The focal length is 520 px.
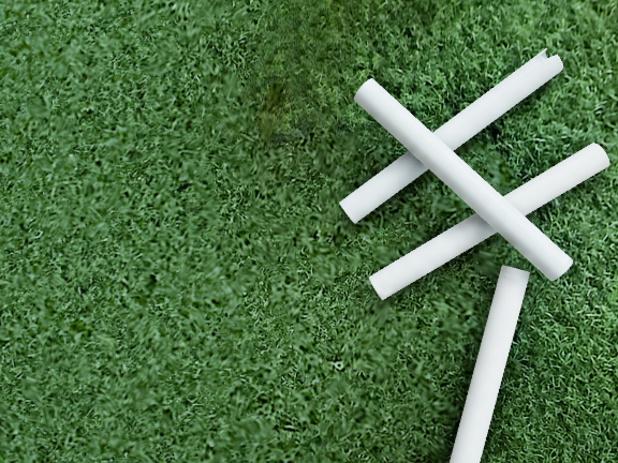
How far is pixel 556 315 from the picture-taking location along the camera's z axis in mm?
553

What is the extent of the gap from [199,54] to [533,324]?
1.664ft

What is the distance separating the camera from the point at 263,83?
0.63 metres

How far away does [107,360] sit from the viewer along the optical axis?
65.7cm

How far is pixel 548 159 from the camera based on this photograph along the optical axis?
56.1 cm

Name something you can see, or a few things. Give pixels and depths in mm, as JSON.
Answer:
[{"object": "white tube", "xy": [496, 324], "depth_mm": 539}]

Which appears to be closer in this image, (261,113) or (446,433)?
(446,433)

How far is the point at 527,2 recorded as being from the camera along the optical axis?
572 mm

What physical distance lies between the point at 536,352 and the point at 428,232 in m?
0.17

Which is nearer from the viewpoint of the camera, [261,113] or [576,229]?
[576,229]

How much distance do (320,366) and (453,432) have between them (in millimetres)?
164

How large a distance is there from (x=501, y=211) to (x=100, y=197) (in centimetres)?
48.0

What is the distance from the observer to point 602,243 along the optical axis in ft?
1.79

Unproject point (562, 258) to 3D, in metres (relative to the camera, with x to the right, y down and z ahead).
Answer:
(0.250, 0.027, 0.502)

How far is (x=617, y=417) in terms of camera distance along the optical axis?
0.54 metres

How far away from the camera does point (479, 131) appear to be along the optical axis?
1.838 ft

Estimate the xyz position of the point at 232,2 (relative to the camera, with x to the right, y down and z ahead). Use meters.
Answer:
(-0.094, -0.282, 0.651)
